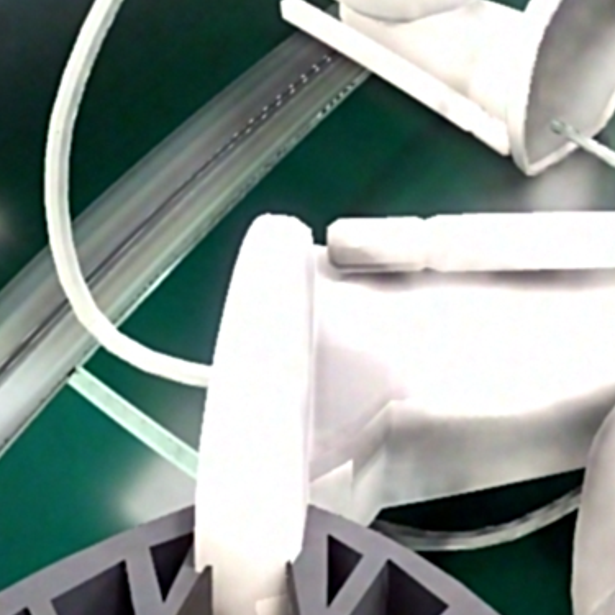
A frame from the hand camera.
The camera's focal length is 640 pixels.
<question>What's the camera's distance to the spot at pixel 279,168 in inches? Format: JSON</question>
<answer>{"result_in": 9.0}</answer>
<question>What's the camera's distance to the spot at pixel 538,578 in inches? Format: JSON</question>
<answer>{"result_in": 5.6}</answer>
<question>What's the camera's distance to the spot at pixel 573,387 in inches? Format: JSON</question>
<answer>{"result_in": 3.9}</answer>
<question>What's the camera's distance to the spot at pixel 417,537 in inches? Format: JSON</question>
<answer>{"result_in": 5.2}</answer>
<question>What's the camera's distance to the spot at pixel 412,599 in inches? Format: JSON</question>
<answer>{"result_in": 2.4}</answer>
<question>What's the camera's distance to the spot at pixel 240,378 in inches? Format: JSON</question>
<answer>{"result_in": 2.8}</answer>
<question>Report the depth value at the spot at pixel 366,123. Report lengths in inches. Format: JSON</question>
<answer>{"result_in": 9.5}</answer>
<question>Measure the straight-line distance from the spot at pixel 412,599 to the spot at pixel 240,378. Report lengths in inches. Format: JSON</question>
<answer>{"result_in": 1.2}</answer>
